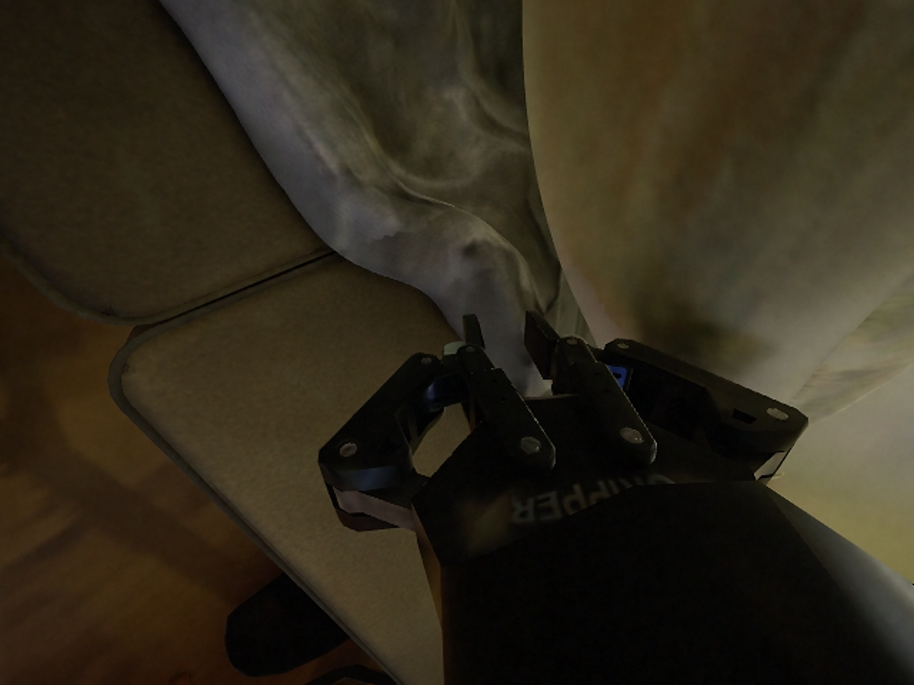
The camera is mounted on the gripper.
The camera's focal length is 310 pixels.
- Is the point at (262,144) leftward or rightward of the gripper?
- left
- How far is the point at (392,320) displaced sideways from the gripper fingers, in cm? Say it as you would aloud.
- eight centimetres to the left
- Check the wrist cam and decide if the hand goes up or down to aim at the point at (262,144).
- up
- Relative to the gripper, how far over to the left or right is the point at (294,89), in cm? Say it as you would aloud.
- eleven centimetres to the left
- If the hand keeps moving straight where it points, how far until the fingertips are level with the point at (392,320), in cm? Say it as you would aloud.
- eleven centimetres
